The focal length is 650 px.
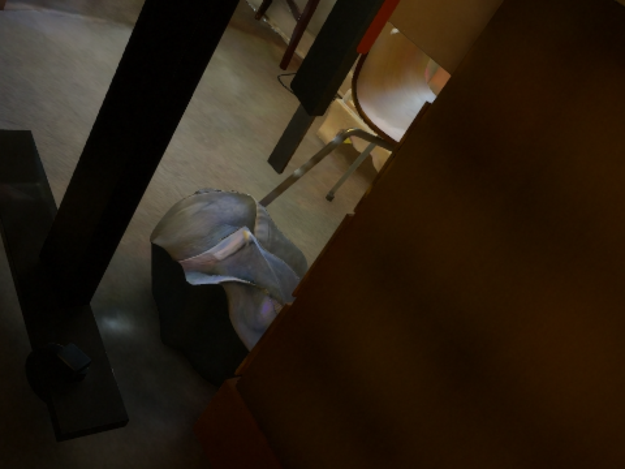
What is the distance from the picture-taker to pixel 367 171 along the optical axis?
2.07 metres

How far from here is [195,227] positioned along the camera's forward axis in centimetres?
106.7

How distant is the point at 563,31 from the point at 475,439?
39.0cm

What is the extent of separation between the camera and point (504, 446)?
621mm

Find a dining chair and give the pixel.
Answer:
[296, 35]

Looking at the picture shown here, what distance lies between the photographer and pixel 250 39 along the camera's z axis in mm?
2484

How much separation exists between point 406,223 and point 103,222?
0.38m

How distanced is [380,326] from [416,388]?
0.08 metres

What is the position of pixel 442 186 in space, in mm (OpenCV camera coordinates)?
(132, -48, 662)

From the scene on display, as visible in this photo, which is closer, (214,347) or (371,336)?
(371,336)

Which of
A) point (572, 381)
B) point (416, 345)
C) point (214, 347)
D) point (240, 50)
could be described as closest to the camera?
point (572, 381)

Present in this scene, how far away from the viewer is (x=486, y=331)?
63.2 centimetres

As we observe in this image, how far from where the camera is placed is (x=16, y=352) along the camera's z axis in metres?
0.90

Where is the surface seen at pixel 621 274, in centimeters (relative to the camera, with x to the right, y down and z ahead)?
(25.7, 3.3, 54.7)

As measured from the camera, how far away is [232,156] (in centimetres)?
167.6

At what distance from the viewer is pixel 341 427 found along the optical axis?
76.1 centimetres

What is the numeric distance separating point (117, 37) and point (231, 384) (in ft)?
4.42

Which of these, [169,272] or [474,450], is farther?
[169,272]
